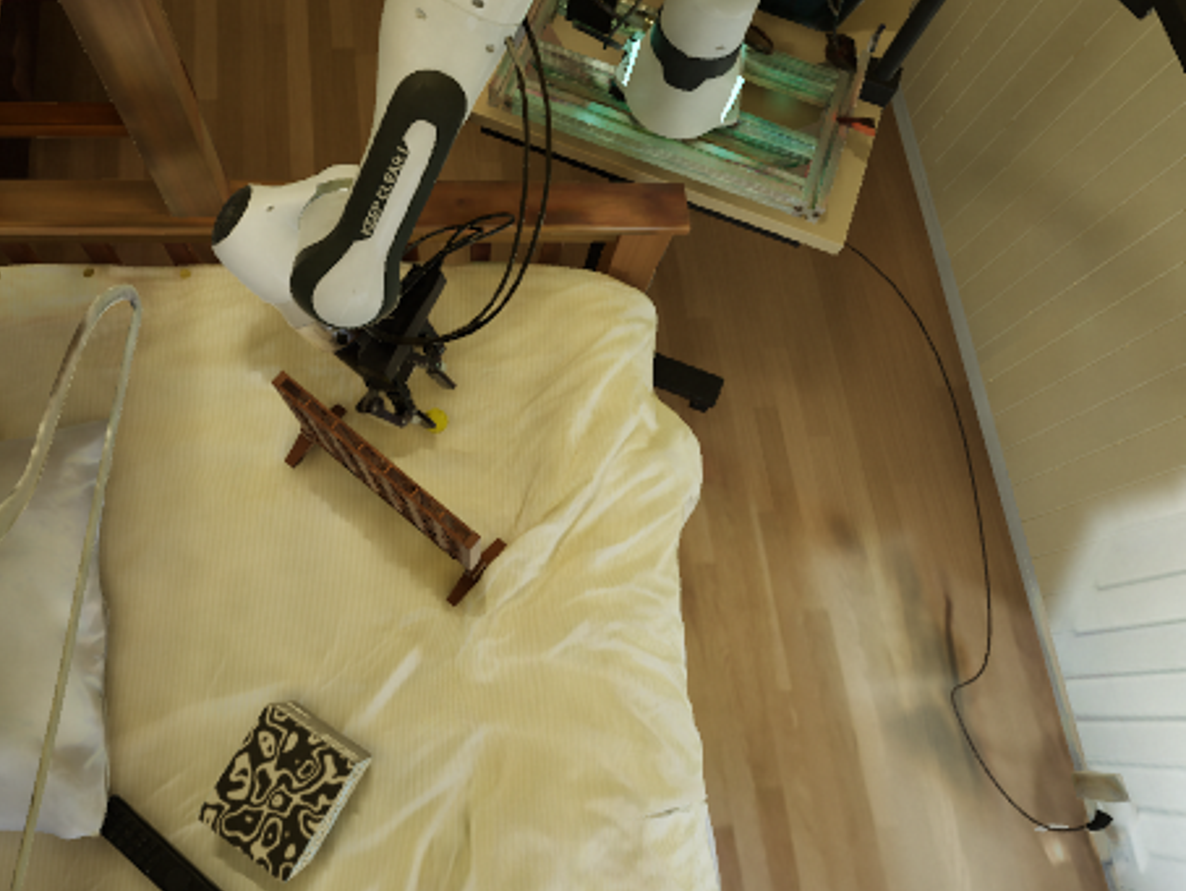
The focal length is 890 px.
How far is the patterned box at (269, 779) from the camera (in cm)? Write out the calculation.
Real size: about 12.7 cm
Endpoints: (232, 755), (333, 820)
Size in pixels = sqrt((333 - 232)^2 + (820 - 755)^2) = 120 px
Distance from the camera = focal length * real size / size in pixels = 890 * 12.7 / 120 = 94.2 cm
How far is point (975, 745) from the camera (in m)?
1.846
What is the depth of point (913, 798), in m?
1.800
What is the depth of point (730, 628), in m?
1.881
